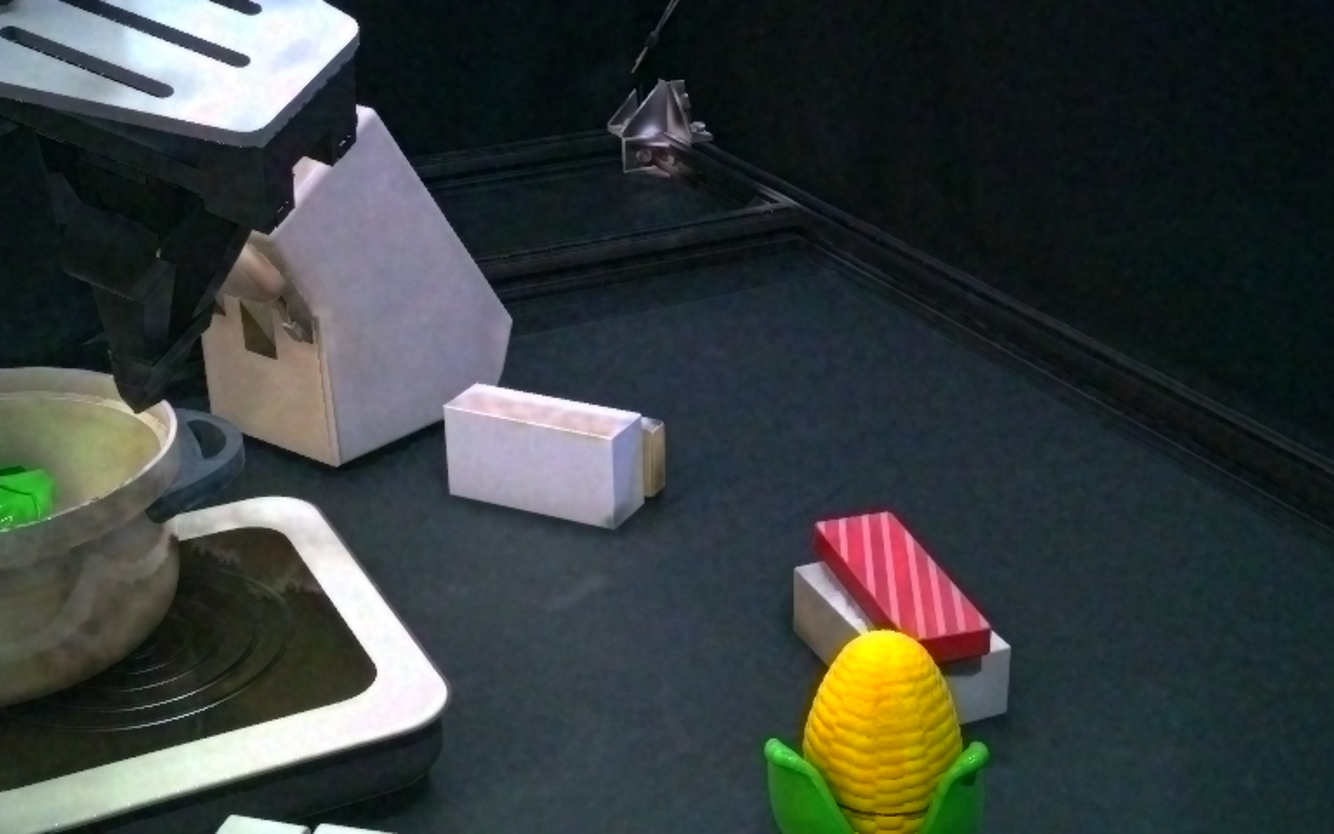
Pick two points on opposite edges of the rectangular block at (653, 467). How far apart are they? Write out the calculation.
True span ≈ 2.8 cm
Endpoints: (652, 418), (654, 496)
Span in pixels = sqrt((654 - 652)^2 + (496 - 418)^2) = 78 px
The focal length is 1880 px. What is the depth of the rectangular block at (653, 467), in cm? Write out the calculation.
Depth = focal length * true span / span in pixels = 1880 * 2.8 / 78 = 67.5 cm
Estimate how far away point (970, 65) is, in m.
0.808
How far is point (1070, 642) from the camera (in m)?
0.586
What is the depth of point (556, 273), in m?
0.885
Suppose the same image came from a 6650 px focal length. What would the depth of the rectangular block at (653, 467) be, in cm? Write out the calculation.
Depth = focal length * true span / span in pixels = 6650 * 2.8 / 78 = 238.7 cm
